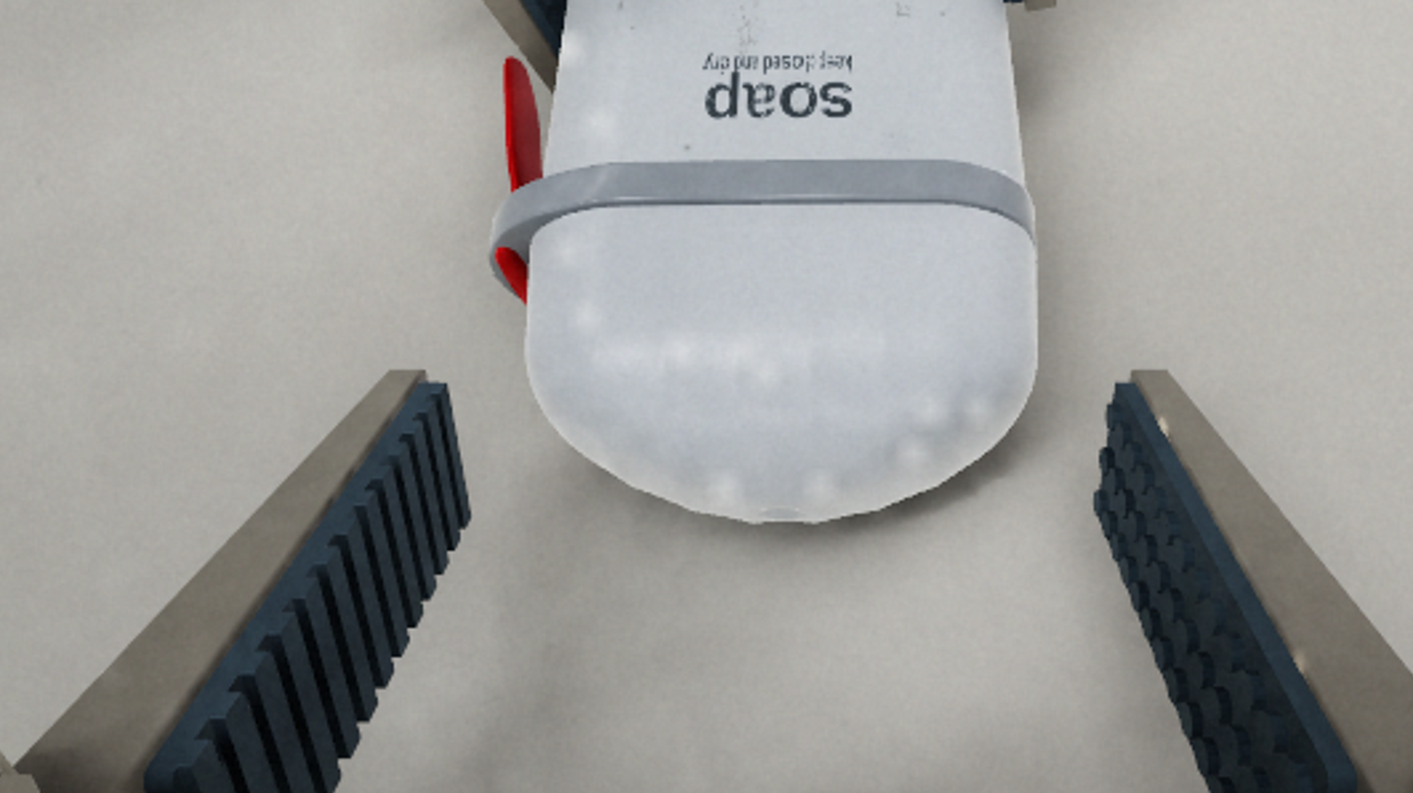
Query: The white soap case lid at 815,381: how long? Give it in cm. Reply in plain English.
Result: Tip to tip, the white soap case lid at 815,381 measures about 6.0 centimeters.
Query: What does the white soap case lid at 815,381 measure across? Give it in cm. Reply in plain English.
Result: The real-world width of the white soap case lid at 815,381 is close to 4.0 centimeters.
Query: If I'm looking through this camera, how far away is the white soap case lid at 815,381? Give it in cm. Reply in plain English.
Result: The camera is separated from the white soap case lid at 815,381 by 11.4 centimeters.
